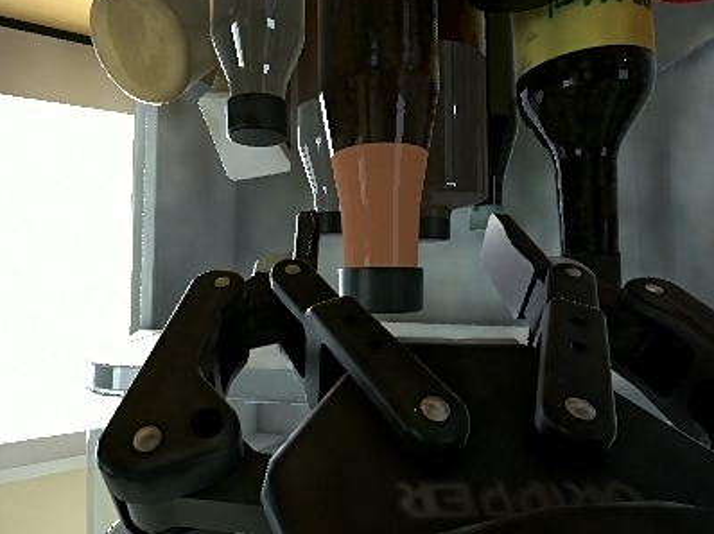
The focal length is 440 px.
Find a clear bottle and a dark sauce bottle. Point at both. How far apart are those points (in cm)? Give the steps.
Clear bottle: pixel (264, 18), depth ~ 20.0 cm
Dark sauce bottle: pixel (592, 90), depth ~ 21.4 cm
Difference across the image ~ 16.0 cm
Depth difference = 21.4 - 20.0 = 1.4 cm
Straight-line distance = sqrt(difference across the image**2 + depth difference**2) = sqrt(16.0**2 + 1.4**2) = 16.1 cm
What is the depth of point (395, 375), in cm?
8.3
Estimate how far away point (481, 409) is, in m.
0.084
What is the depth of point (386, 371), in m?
0.084
